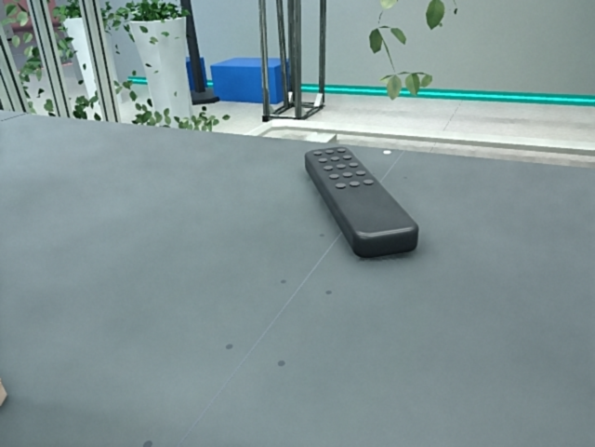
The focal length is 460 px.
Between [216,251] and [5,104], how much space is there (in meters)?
0.860

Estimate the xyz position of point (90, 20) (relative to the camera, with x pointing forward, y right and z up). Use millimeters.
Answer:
(1029, -466, 458)

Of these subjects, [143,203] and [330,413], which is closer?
[330,413]

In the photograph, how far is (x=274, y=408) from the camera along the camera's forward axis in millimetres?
160

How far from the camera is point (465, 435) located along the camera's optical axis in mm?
146

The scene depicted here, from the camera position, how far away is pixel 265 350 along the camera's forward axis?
0.606 feet

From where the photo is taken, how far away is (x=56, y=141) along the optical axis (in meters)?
0.462

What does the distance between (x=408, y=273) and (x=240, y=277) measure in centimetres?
8.4

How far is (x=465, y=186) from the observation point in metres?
0.311

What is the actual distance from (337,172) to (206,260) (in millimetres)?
109

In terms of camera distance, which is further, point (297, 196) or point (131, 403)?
point (297, 196)

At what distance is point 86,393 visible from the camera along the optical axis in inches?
6.71

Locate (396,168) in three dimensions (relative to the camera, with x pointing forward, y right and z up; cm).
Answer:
(34.7, 7.5, 4.2)

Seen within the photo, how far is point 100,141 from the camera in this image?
453 mm

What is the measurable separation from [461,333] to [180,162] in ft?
0.906

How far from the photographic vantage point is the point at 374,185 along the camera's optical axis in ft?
0.928

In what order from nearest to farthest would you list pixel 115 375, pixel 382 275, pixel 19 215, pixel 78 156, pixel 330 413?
pixel 330 413
pixel 115 375
pixel 382 275
pixel 19 215
pixel 78 156

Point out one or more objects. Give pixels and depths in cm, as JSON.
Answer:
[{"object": "black remote control", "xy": [355, 201], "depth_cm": 26.5}]
